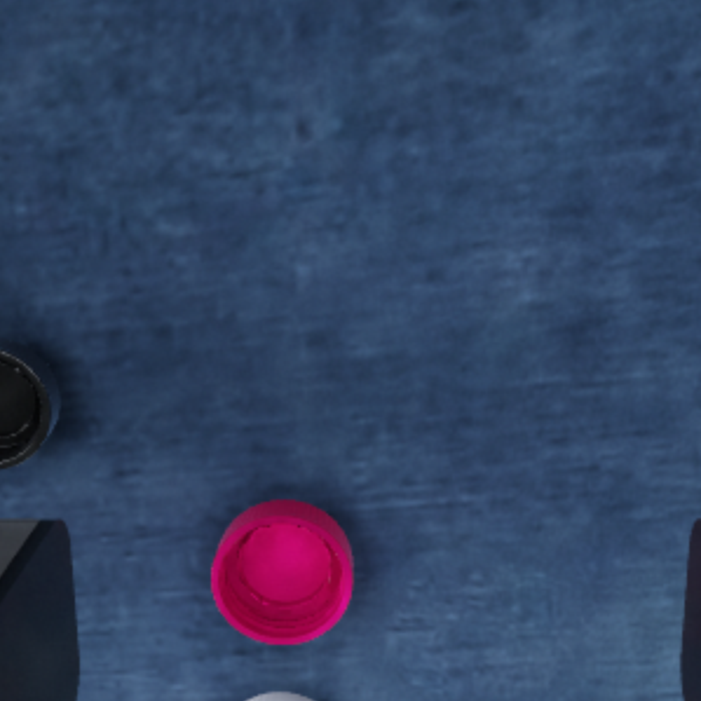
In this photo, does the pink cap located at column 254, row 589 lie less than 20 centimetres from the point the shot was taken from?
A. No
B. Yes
A. No
